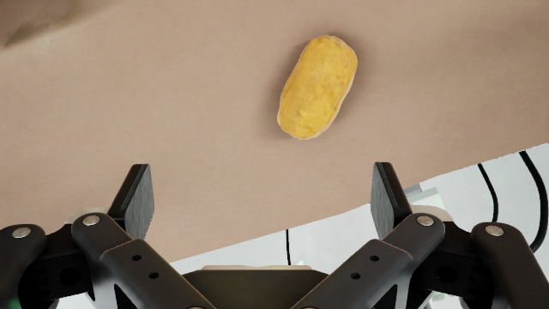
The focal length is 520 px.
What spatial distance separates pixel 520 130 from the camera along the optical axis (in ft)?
1.491

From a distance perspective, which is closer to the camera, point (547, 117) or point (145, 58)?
point (145, 58)

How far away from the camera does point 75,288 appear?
15.5 centimetres

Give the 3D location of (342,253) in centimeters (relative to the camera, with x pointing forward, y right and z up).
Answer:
(58.7, 7.7, -11.2)

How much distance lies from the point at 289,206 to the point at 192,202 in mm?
92

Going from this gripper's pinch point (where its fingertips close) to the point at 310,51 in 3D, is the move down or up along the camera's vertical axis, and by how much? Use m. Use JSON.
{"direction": "up", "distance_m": 0.081}

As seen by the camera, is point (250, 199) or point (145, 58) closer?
point (145, 58)

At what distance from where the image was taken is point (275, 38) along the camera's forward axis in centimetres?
40.4

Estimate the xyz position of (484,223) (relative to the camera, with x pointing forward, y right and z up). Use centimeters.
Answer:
(15.2, 6.1, -2.0)

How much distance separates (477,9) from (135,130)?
0.956ft

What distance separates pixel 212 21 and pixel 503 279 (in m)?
0.314

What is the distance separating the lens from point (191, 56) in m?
0.411

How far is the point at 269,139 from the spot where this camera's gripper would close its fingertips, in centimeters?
24.4

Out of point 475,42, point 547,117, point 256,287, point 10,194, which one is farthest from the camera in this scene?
point 10,194

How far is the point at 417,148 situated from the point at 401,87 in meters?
0.063

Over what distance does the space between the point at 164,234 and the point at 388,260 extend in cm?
41.1

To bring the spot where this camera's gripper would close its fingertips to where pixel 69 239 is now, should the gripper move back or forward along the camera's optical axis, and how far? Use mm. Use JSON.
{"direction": "back", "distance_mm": 56}

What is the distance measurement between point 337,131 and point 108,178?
21.2cm

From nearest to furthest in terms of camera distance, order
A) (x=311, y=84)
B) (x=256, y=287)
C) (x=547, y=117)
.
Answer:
(x=256, y=287) < (x=311, y=84) < (x=547, y=117)

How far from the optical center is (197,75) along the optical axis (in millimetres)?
420

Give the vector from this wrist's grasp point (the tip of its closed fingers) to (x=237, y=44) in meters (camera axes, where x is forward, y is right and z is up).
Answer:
(0.194, -0.024, 0.092)

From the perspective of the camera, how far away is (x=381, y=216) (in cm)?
18.2

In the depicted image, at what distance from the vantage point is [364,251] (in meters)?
0.135

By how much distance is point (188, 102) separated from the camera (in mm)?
434

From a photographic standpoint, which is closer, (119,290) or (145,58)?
(119,290)

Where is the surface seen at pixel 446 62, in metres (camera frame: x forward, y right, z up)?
(0.418, 0.138, 0.074)

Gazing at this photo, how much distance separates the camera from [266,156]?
1.527 ft
